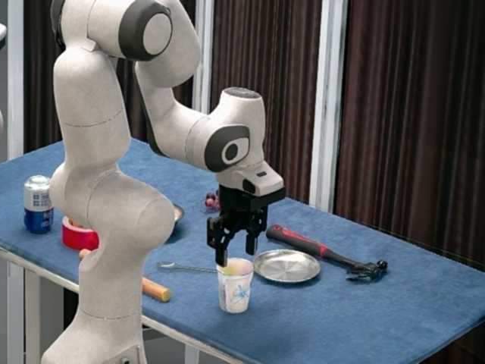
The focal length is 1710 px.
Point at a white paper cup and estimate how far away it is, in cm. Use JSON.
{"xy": [236, 283], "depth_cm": 323.8}
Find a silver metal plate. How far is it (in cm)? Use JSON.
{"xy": [275, 263], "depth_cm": 346.3}
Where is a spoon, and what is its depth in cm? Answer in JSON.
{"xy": [166, 265], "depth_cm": 343.6}
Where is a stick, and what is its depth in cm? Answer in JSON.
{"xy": [154, 288], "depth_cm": 330.6}
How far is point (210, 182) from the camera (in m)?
3.818
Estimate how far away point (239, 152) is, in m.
3.066
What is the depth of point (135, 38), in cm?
269.6
